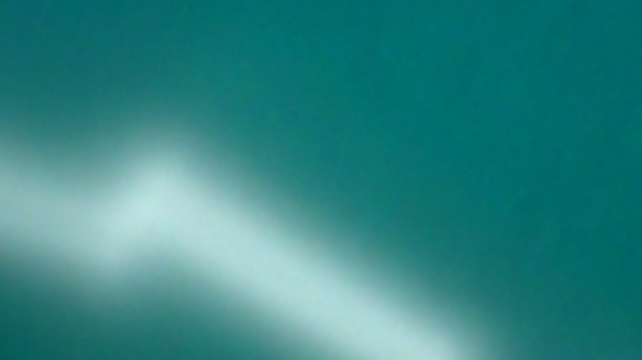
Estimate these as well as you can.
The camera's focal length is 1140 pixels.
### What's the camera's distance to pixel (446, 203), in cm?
around 24.4 cm

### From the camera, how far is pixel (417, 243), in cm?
around 24.2 cm

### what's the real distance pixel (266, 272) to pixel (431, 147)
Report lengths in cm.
around 4.4 cm

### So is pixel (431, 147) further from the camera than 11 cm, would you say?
yes

